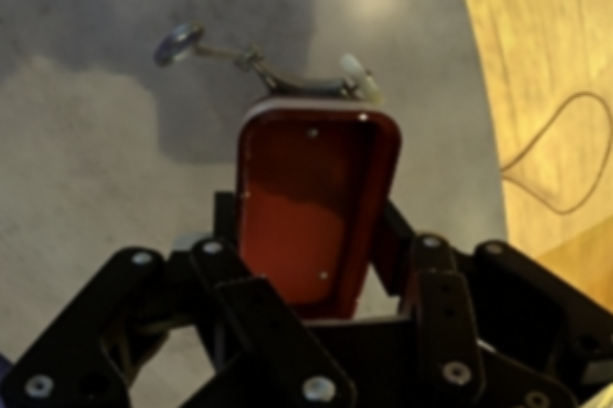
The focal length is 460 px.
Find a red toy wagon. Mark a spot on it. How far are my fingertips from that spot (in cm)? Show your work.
Where the fingertips would meet: at (298, 213), depth: about 17.0 cm
Red toy wagon: at (337, 193), depth: about 16.0 cm
Ahead = object depth - fingertip depth = 16.0 - 17.0 = -1.0 cm
Right of the fingertips: about 1.2 cm
Down from the fingertips: about -0.8 cm
Total distance = sqrt(ahead^2 + right^2 + down^2) = sqrt((-1.0)^2 + 1.2^2 + (-0.8)^2) = 1.8 cm
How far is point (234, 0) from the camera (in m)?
0.215
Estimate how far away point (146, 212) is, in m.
0.279
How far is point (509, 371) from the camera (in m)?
0.076
